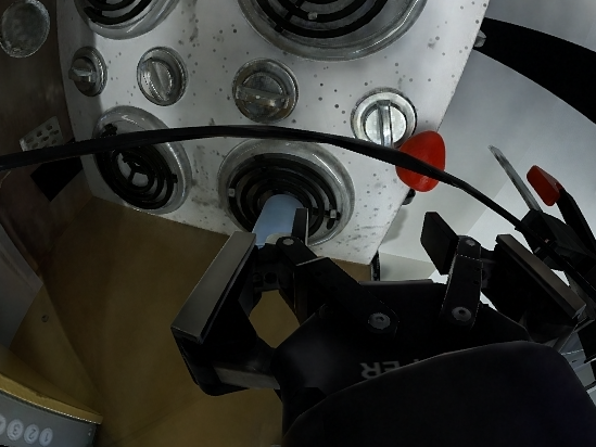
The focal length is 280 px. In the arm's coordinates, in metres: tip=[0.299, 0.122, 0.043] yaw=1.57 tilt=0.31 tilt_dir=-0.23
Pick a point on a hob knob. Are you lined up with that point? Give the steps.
Hob knob: at (267, 96)
Spot straight below the gripper: (361, 149)
Gap right in the picture: about -0.073 m
Gap up in the picture: about 0.049 m
Picture right, in the arm's axes = (cos(yaw), sin(yaw)) = (cos(1.57), sin(1.57)) = (0.001, 1.000)
Picture up, in the arm's axes = (-sin(yaw), cos(yaw)) = (-1.000, 0.001)
Move = gap right * picture right + gap up * picture up = -0.073 * (0.001, 1.000) + 0.049 * (-1.000, 0.001) = (-0.049, -0.073) m
Goal = tip + move = (0.299, 0.122) + (-0.049, -0.073) = (0.250, 0.049) m
Length of the move = sqrt((-0.049)^2 + (-0.073)^2) = 0.088 m
Lined up (within 0.02 m)? 0.088 >= 0.02, so no
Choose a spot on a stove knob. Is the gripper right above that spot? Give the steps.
Stove knob: at (382, 125)
Spot straight below the gripper: (361, 149)
Gap right in the picture: about 0.012 m
Gap up in the picture: about 0.034 m
Picture right, in the arm's axes = (cos(yaw), sin(yaw)) = (cos(1.57), sin(1.57)) = (0.001, 1.000)
Picture up, in the arm's axes = (-sin(yaw), cos(yaw)) = (-1.000, 0.001)
Move = gap right * picture right + gap up * picture up = 0.012 * (0.001, 1.000) + 0.034 * (-1.000, 0.001) = (-0.034, 0.012) m
Goal = tip + move = (0.299, 0.122) + (-0.034, 0.012) = (0.265, 0.134) m
Length of the move = sqrt((-0.034)^2 + 0.012^2) = 0.036 m
Lined up (within 0.02 m)? 0.036 >= 0.02, so no
